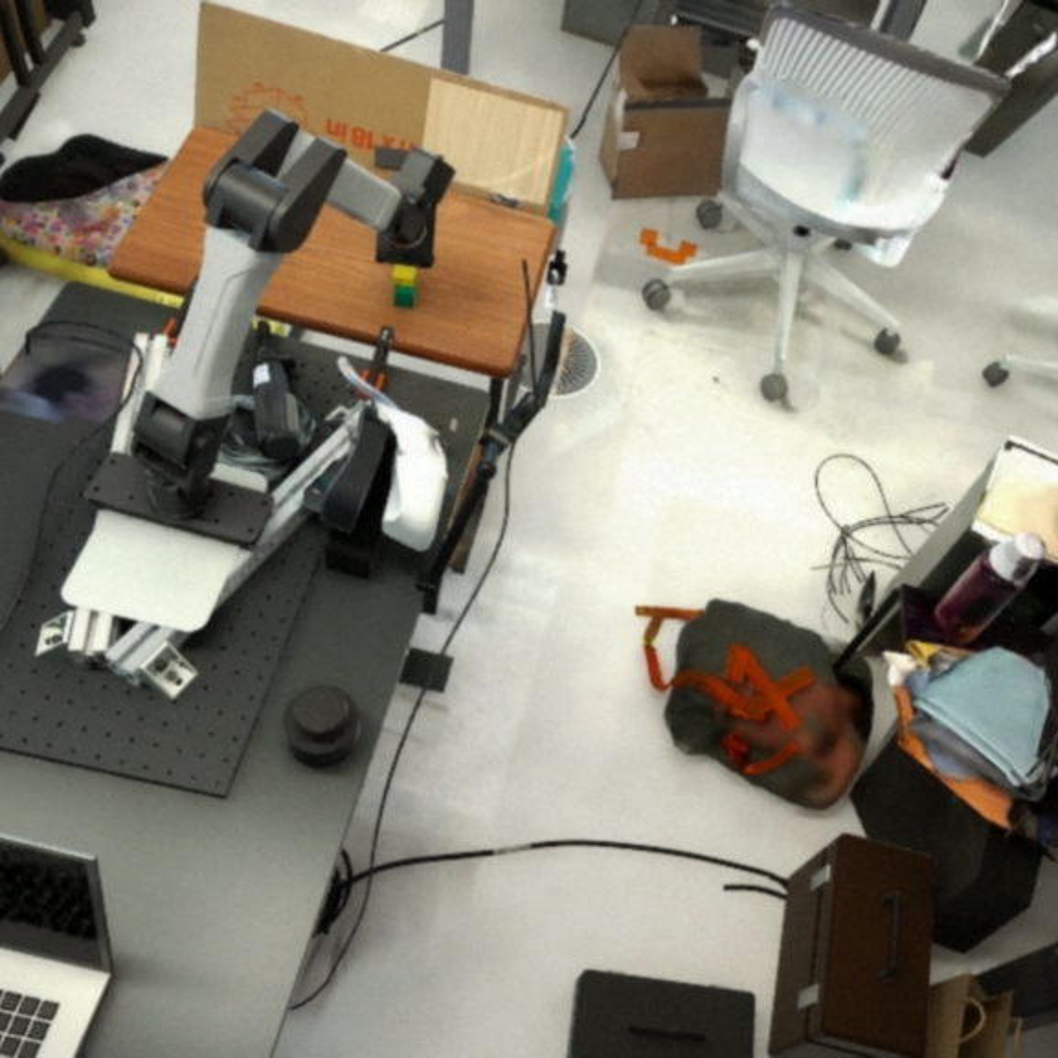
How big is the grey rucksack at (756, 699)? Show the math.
True size ≈ 47.1 cm
Opposite edges: (646, 659), (868, 740)
Size in the image = √((868 − 646)² + (740 − 659)²) = 236 px
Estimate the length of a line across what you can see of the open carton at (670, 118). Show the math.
True size ≈ 44.3 cm
Opposite edges: (655, 198), (689, 25)
Size in the image = √((689 − 655)² + (198 − 25)²) = 176 px
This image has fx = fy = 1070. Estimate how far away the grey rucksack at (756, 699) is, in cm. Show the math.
Depth = focal length × true size ÷ size in the image = 1070 × 47.1 ÷ 236 = 213.5 cm
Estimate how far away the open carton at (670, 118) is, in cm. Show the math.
Depth = focal length × true size ÷ size in the image = 1070 × 44.3 ÷ 176 = 269.3 cm
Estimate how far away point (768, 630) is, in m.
2.196
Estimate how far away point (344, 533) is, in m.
1.302
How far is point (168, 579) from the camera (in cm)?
121.5
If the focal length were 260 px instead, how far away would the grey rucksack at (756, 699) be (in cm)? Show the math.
Depth = focal length × true size ÷ size in the image = 260 × 47.1 ÷ 236 = 51.9 cm
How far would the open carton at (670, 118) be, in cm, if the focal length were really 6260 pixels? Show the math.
Depth = focal length × true size ÷ size in the image = 6260 × 44.3 ÷ 176 = 1575.7 cm
